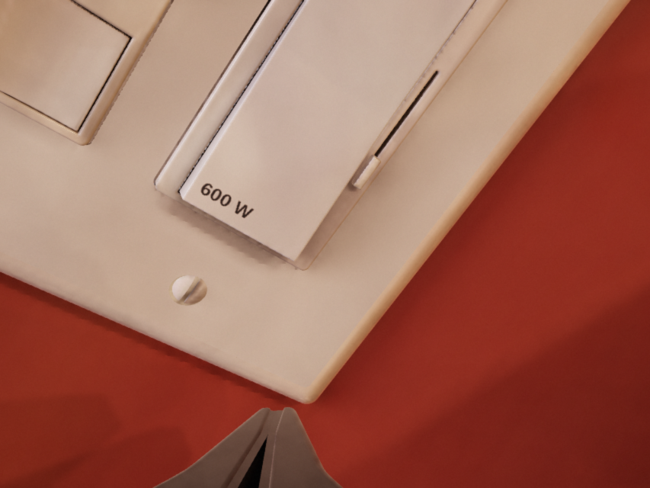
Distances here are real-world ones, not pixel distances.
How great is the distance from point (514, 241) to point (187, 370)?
0.256 feet

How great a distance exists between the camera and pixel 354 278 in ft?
0.433

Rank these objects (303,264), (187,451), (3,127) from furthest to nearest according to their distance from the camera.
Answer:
(187,451)
(303,264)
(3,127)

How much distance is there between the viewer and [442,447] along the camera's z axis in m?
0.168

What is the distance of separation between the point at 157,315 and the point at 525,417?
3.96 inches

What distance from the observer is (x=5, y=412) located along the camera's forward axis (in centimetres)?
13.8

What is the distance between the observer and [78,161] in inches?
4.35

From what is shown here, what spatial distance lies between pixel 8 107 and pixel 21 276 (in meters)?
0.031

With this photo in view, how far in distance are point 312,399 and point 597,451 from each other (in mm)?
90

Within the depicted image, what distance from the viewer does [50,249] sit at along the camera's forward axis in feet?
0.381

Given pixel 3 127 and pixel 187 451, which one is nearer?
pixel 3 127

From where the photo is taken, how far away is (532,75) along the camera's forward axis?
0.121 meters

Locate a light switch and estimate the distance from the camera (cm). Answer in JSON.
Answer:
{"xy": [360, 78], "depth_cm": 11.2}

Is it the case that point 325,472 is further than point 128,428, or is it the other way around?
point 128,428

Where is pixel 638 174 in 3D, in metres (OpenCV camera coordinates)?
(0.070, -0.015, 0.145)

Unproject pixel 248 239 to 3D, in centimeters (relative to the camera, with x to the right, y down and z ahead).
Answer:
(-1.4, -0.1, 12.2)

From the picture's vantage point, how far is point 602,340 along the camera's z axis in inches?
6.45

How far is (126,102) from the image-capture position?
108mm
